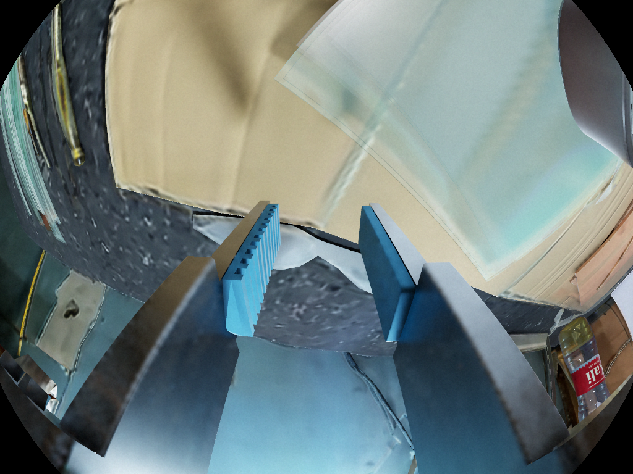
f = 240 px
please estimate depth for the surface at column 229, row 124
About 10.1 centimetres.
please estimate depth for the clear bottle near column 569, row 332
About 29.8 centimetres.
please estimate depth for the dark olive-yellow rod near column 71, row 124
About 8.5 centimetres.
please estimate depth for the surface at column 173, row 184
About 12.3 centimetres.
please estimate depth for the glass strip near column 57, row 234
About 15.8 centimetres.
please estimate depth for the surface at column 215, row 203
About 13.2 centimetres.
